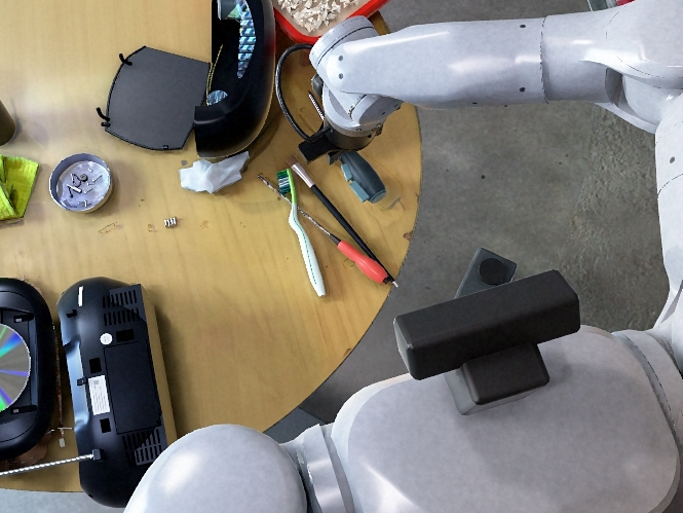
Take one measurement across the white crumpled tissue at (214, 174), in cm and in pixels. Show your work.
Real size ≈ 8.8 cm
Edges: (180, 181), (241, 170)
Apparent size = √((241 − 180)² + (181 − 170)²) = 62 px
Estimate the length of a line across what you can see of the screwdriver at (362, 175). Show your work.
Real size ≈ 4.1 cm
Edges: (349, 185), (373, 168)
Apparent size = √((373 − 349)² + (185 − 168)²) = 29 px
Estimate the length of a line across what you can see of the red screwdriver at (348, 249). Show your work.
Real size ≈ 16.6 cm
Edges: (296, 206), (388, 282)
Apparent size = √((388 − 296)² + (282 − 206)²) = 119 px
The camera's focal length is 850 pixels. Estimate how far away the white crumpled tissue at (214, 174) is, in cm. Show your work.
Distance from the camera = focal length × real size ÷ apparent size = 850 × 8.8 ÷ 62 = 120.6 cm
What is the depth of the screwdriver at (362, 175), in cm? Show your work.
Distance from the camera = focal length × real size ÷ apparent size = 850 × 4.1 ÷ 29 = 120.2 cm
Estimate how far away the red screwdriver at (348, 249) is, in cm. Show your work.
Distance from the camera = focal length × real size ÷ apparent size = 850 × 16.6 ÷ 119 = 118.6 cm
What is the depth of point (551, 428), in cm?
55.7
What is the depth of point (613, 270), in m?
1.900
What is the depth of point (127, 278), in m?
1.172
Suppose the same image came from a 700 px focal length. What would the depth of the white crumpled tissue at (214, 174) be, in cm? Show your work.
Distance from the camera = focal length × real size ÷ apparent size = 700 × 8.8 ÷ 62 = 99.4 cm
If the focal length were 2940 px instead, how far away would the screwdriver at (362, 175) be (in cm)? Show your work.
Distance from the camera = focal length × real size ÷ apparent size = 2940 × 4.1 ÷ 29 = 415.7 cm
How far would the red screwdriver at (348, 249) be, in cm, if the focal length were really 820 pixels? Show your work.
Distance from the camera = focal length × real size ÷ apparent size = 820 × 16.6 ÷ 119 = 114.4 cm
